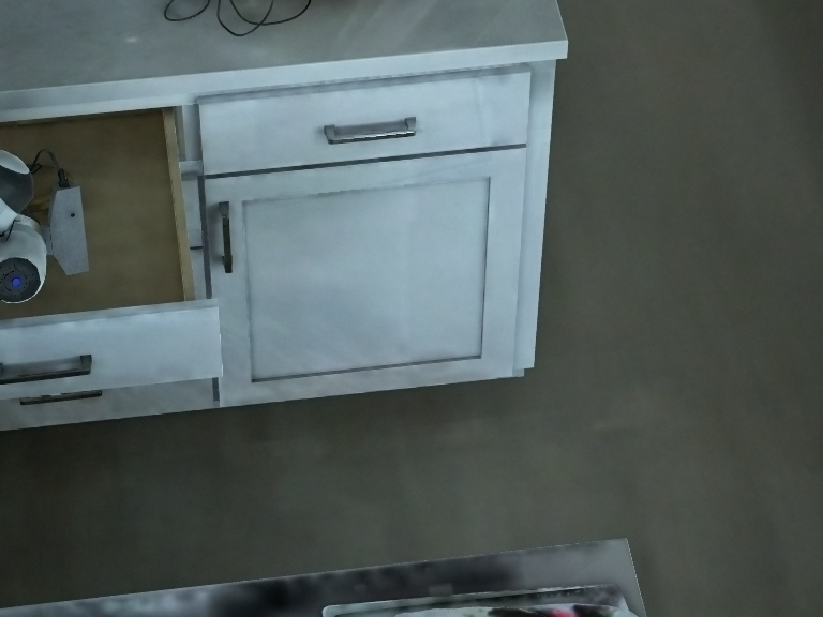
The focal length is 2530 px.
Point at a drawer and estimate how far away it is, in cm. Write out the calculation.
Location: (455, 124)
Edge pixels: (200, 135), (529, 104)
Span in pixels = sqrt((529 - 200)^2 + (135 - 104)^2) = 330 px
Real span: about 52.9 cm
Depth = focal length * real span / span in pixels = 2530 * 52.9 / 330 = 405.6 cm
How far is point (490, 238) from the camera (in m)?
4.30
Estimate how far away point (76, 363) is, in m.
3.73
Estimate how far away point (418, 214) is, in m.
4.24
